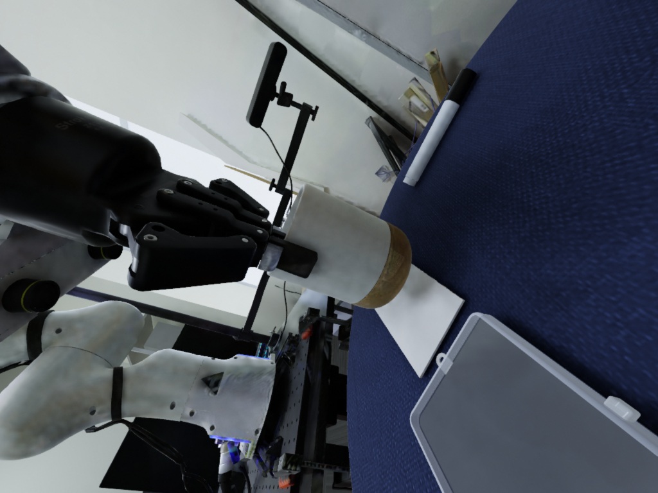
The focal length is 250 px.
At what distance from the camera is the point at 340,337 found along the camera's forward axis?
500mm

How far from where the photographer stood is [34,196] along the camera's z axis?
0.122 meters

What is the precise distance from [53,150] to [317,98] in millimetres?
1214

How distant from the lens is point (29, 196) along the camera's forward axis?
0.122m

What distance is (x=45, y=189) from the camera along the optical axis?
0.121 metres

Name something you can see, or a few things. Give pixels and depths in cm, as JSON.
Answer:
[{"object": "white rectangular slab", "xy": [413, 320], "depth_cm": 23.8}, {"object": "white mug", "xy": [367, 253], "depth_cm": 19.7}, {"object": "slat", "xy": [439, 77], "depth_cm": 73.9}, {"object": "white marker", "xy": [424, 153], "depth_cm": 31.9}]

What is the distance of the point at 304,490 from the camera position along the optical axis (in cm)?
32.0

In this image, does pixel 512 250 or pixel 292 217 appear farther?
pixel 292 217

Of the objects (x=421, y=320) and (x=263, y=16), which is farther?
(x=263, y=16)

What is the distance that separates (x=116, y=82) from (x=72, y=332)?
1.293 m

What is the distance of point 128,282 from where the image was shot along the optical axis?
0.119 metres

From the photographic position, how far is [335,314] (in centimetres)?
157.0

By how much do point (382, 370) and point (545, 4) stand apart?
385mm

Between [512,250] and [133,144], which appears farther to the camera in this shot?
[512,250]

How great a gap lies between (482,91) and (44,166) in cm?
36.5

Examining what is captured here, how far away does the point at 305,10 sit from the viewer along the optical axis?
0.946 metres

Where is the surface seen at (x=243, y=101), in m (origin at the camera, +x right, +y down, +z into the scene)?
(-0.403, -0.686, 1.181)

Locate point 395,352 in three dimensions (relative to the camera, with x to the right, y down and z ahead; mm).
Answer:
(68, 109, 257)
